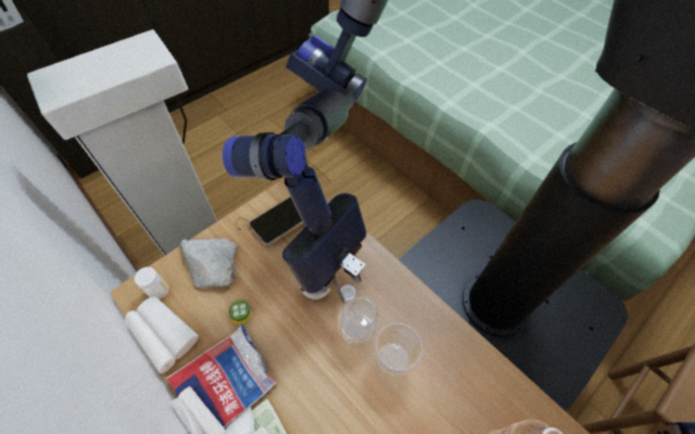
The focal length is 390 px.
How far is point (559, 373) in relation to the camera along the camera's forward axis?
3.391ft

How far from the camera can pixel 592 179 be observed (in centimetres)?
61.1

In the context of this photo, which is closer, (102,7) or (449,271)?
(449,271)

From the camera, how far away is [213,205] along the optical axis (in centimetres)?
181.0

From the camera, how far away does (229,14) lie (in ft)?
6.574

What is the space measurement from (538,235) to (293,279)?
1.591 ft

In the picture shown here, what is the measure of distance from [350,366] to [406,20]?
1576 mm

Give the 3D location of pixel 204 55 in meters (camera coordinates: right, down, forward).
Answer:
(-0.745, -0.841, 2.055)

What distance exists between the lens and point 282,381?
69.3cm

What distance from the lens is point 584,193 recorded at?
2.081 feet

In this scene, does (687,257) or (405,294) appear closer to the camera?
(405,294)

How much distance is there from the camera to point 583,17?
179.1 centimetres

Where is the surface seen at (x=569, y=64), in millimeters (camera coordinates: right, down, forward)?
(898, -617, 1593)

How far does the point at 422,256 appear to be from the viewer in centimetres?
122.2

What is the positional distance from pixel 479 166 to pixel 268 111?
124.2 centimetres

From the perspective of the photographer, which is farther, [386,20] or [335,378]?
[386,20]

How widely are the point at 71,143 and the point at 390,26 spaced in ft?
4.913
